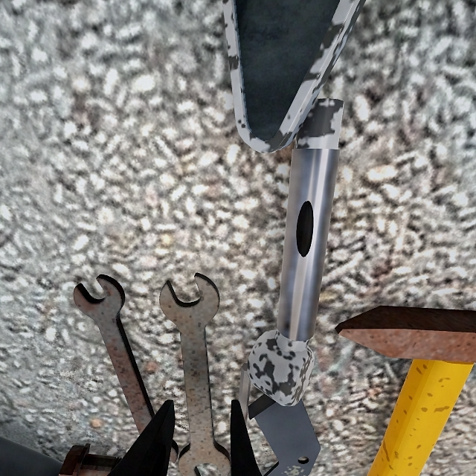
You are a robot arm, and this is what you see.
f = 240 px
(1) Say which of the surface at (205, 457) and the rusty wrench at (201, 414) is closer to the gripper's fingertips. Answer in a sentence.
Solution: Closest is the rusty wrench at (201, 414).
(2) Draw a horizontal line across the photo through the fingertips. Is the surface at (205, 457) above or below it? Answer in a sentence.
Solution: The surface at (205, 457) appears below the fingertips in the photo.
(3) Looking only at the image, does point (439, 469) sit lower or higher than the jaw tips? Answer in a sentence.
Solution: In the image, point (439, 469) appears lower than the jaw tips.
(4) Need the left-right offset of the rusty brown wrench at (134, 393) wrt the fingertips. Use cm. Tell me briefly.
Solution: Should be 3.7 centimetres left.
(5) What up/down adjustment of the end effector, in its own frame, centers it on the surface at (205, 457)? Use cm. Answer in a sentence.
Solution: The gripper's vertical error to the surface at (205, 457), expressed in its own frame, is 5.4 centimetres down.
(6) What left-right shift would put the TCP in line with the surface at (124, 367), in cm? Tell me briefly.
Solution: 4.0 centimetres left to line up with the surface at (124, 367).
